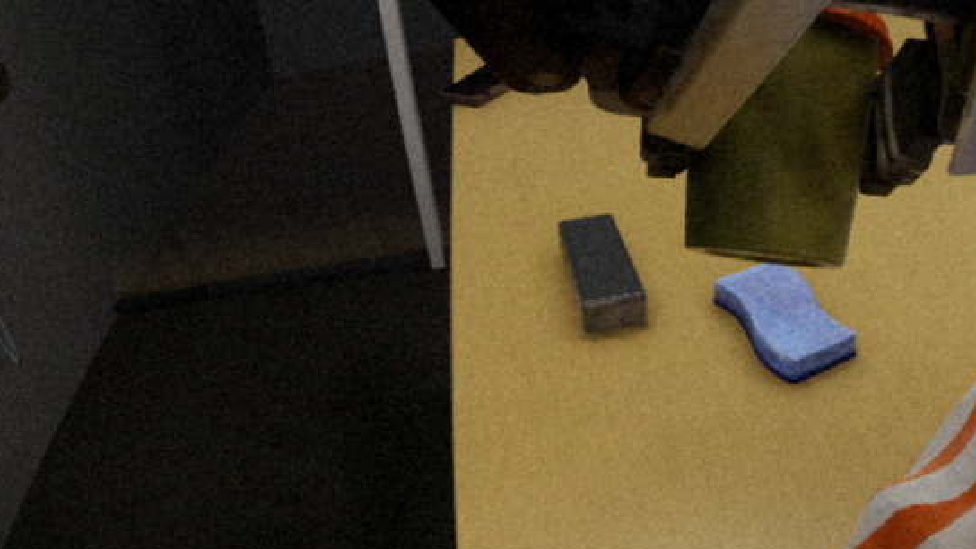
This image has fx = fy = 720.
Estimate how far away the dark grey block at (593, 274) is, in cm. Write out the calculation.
True size ≈ 5.2 cm
Edges: (570, 281), (633, 263)
Apparent size = √((633 - 570)² + (281 - 263)²) = 66 px
Depth = focal length × true size / apparent size = 720 × 5.2 / 66 = 56.7 cm
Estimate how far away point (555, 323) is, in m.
0.567
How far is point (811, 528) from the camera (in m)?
0.388
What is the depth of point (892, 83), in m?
0.137
